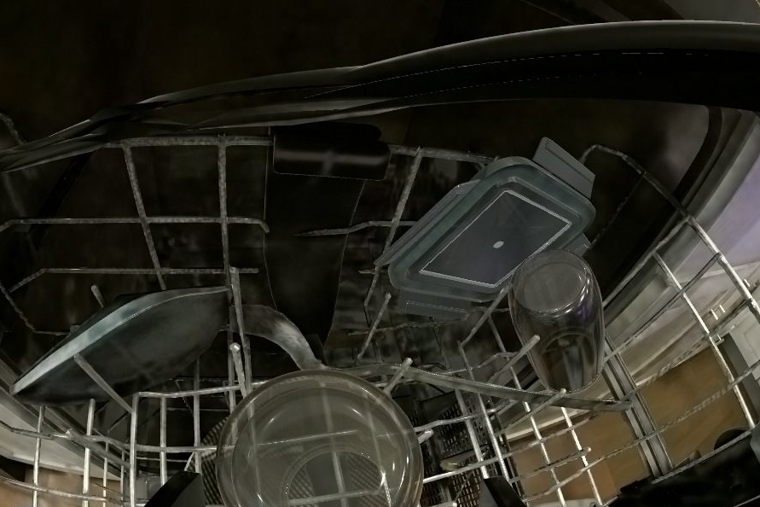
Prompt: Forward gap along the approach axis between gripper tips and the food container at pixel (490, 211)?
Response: 4.9 inches

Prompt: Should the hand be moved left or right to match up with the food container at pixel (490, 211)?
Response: right

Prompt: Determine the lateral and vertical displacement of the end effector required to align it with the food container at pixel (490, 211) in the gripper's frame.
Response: right 3.8 inches, then up 4.6 inches

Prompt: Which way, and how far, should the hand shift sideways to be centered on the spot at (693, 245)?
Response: right 12.0 inches

